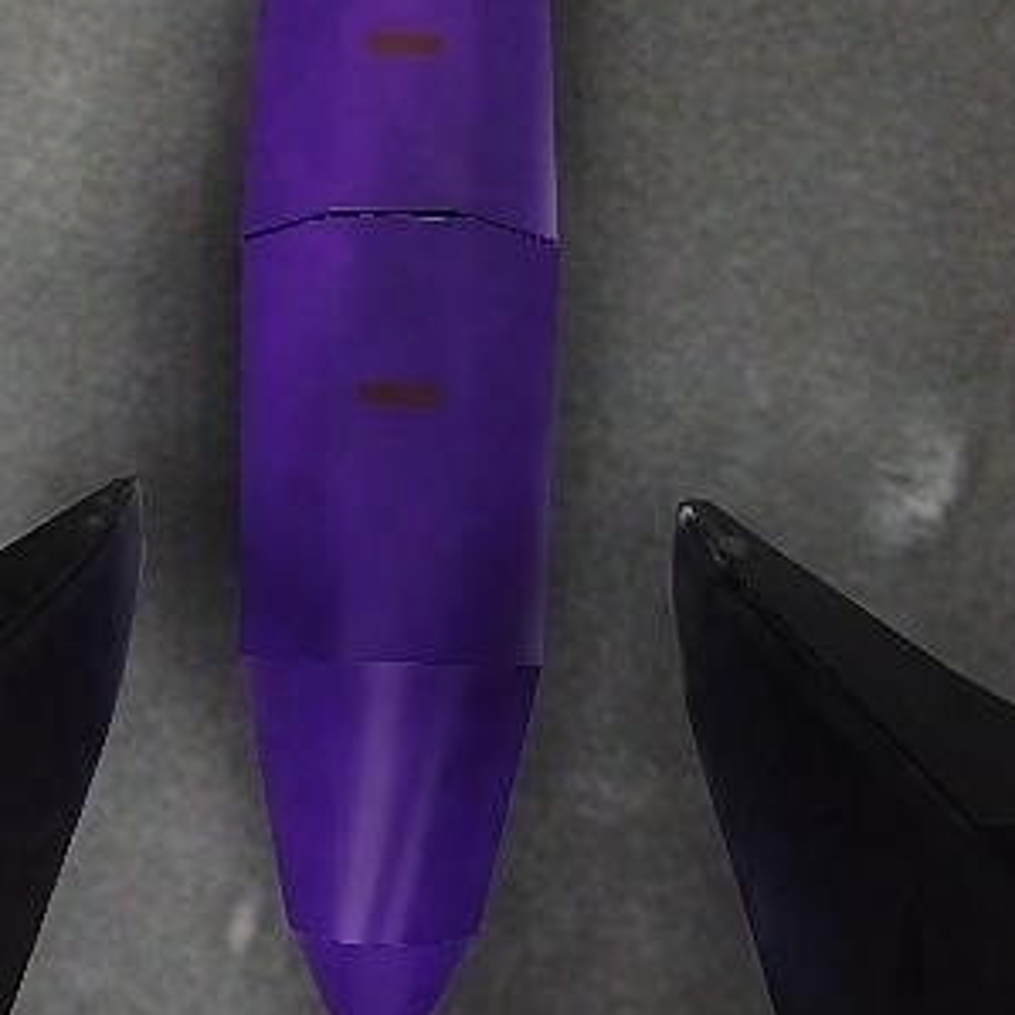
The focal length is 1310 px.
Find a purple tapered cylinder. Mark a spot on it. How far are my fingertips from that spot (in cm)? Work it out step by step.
Where the fingertips would meet: pixel (404, 533), depth ~ 13.4 cm
Purple tapered cylinder: pixel (371, 585), depth ~ 12.6 cm
Ahead = object depth - fingertip depth = 12.6 - 13.4 = -0.8 cm
Right of the fingertips ~ -0.3 cm
Down from the fingertips ~ 0.4 cm
Straight-line distance = sqrt(ahead**2 + right**2 + down**2) = sqrt((-0.8)**2 + (-0.3)**2 + 0.4**2) = 0.9 cm
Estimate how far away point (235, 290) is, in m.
0.164
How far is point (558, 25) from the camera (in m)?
0.168
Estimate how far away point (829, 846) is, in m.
0.093
